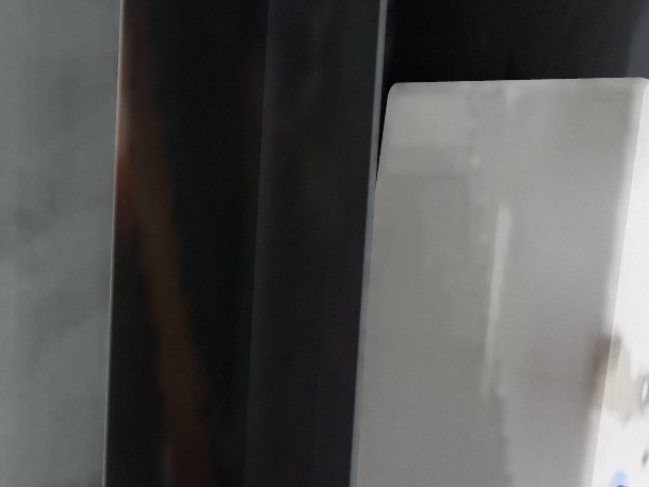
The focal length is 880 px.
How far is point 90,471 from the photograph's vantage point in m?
0.172

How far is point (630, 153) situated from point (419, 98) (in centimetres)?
4.9

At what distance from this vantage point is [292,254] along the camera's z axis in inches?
2.37

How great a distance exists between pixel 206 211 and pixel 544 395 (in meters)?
0.120

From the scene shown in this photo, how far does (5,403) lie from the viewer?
0.157m

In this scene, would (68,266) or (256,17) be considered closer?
(256,17)

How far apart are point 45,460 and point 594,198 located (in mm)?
114

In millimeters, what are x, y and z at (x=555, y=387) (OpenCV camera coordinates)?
(43, 27, 164)

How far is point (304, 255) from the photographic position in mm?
61

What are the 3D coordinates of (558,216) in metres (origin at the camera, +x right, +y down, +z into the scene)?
(0.045, -0.005, 0.167)

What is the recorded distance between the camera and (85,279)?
16.8cm

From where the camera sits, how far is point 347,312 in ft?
0.214

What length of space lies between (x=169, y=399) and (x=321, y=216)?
0.057 feet

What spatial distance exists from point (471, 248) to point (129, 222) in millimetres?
121

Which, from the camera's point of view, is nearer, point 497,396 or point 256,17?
point 256,17

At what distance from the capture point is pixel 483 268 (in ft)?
0.581

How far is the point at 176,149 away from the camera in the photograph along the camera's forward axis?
6.2 cm

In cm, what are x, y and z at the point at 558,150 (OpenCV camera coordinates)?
(4.5, -1.8, 16.9)

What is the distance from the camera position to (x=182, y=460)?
6.3 centimetres
